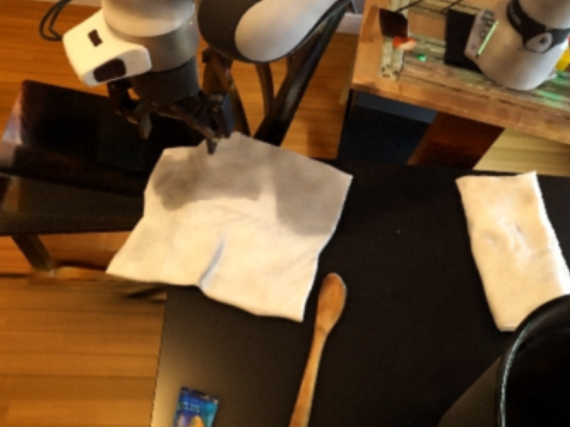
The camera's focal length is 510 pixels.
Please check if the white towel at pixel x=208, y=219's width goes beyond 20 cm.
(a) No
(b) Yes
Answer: b
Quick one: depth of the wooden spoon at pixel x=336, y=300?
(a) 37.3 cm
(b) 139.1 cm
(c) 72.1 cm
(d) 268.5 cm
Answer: c
